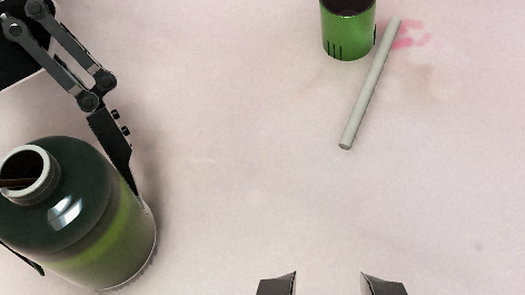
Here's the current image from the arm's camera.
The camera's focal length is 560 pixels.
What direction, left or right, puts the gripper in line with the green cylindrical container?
right

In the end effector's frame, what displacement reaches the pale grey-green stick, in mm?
right: 26 mm, then up: 73 mm, then forward: 130 mm

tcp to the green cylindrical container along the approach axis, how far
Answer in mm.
153 mm

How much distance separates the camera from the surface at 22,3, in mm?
261 mm

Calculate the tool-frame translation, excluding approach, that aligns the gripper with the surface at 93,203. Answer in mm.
left: 105 mm, then up: 26 mm

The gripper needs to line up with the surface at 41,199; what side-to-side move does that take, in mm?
left: 125 mm

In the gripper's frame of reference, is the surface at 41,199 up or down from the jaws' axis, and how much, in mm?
up: 29 mm

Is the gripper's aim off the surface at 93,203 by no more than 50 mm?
no

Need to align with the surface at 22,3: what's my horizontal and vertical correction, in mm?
left: 141 mm, then up: 117 mm

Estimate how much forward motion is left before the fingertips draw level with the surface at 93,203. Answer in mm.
21 mm

